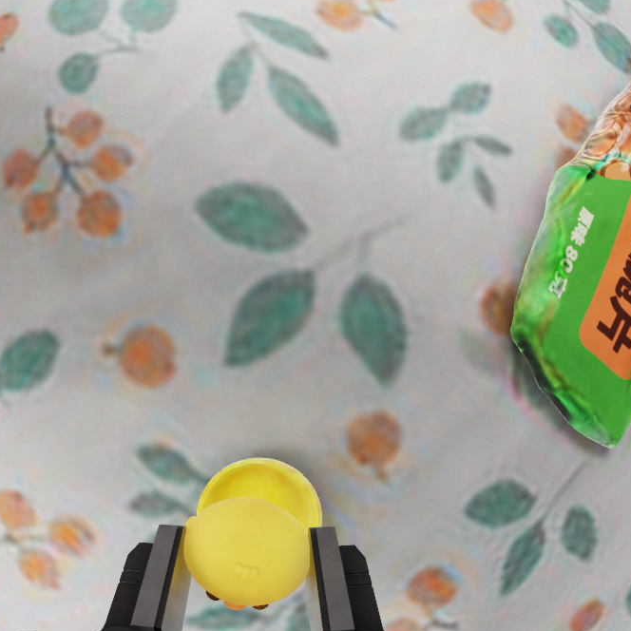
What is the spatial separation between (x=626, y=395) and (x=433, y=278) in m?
0.10

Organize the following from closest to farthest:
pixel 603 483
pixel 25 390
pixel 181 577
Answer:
pixel 181 577, pixel 25 390, pixel 603 483

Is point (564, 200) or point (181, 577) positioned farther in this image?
point (564, 200)

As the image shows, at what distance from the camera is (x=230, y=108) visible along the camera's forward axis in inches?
8.05

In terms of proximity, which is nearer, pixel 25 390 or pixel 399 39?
pixel 25 390

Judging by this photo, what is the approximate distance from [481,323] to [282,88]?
0.443 feet

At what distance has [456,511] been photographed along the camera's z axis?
0.20 meters

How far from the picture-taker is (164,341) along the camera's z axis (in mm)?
197

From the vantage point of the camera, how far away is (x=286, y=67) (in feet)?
0.68

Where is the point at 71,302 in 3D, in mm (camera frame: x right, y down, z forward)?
(-103, -5, 194)

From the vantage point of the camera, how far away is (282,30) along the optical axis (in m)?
0.21

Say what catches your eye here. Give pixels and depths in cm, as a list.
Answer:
- yellow rounded toy [219,545]: 10.7 cm

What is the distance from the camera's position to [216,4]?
0.21 meters

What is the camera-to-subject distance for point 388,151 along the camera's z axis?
0.688 feet

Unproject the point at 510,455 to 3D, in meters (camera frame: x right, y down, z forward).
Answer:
(0.089, 0.063, 0.208)

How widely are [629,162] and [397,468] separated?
0.17 meters

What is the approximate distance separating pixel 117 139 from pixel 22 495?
0.17 m

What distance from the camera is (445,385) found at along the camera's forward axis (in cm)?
20.7
